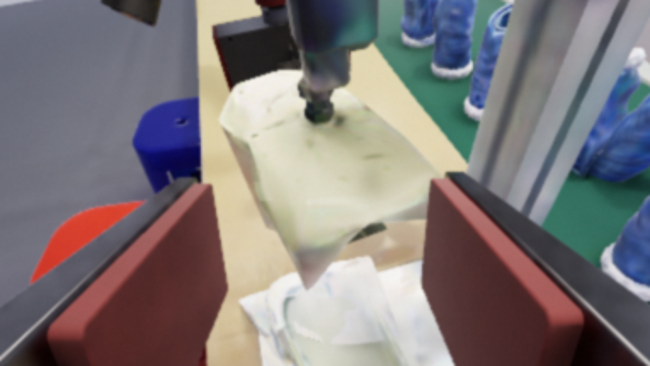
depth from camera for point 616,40 The camera is 176 millimetres from point 616,40.
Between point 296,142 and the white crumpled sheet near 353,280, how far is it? I'd say 211 millimetres.
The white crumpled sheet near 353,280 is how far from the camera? That's 347 millimetres.
